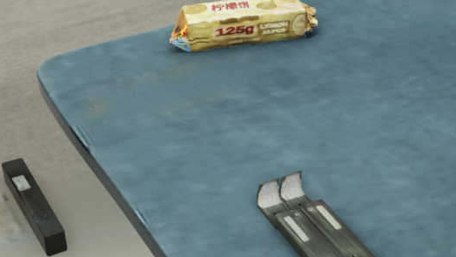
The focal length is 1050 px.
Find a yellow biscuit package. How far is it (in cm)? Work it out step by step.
Location: (216, 21)
Endpoints: (173, 30), (314, 12)
Apparent span = √((314 - 173)² + (30 - 12)²) = 142 px
Real span ≈ 21.4 cm
Depth = focal length · real span / apparent span = 1050 · 21.4 / 142 = 158.2 cm
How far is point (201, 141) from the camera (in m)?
1.319
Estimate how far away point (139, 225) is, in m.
1.189
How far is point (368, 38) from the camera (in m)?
1.527
